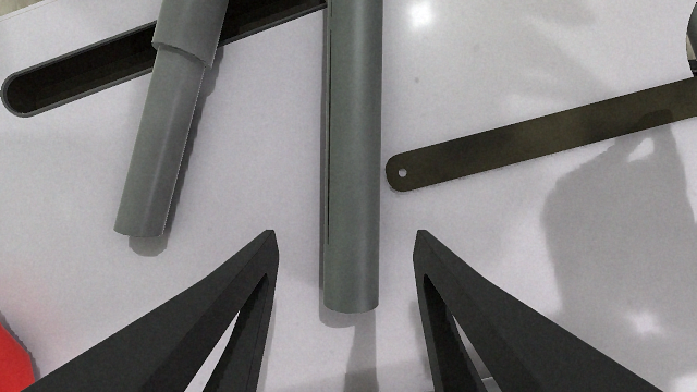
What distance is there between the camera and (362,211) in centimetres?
12.8

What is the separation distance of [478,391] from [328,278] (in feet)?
0.242

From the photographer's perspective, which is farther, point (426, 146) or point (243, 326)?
point (426, 146)

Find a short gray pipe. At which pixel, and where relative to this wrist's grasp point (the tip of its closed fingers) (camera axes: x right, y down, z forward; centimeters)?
[147,191], offset (-9.5, -1.9, 3.4)

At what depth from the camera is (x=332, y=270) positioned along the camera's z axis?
130mm

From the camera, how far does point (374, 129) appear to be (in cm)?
13.1

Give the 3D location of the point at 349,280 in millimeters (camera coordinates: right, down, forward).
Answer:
(0, 38, 127)

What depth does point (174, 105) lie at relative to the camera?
136mm

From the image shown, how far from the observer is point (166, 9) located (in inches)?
5.11

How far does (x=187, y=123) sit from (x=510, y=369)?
0.160 m

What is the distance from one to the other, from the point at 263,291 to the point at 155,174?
91mm

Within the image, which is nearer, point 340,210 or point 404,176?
point 340,210

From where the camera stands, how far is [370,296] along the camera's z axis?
131 mm

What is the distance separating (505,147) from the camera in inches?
6.01

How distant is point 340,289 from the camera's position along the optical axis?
12.8cm

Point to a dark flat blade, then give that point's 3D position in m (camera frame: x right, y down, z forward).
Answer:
(479, 149), at (0.071, -0.025, 0.153)

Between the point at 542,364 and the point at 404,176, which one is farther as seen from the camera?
the point at 404,176

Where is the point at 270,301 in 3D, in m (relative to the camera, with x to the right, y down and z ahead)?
(-0.026, 0.034, 0.093)
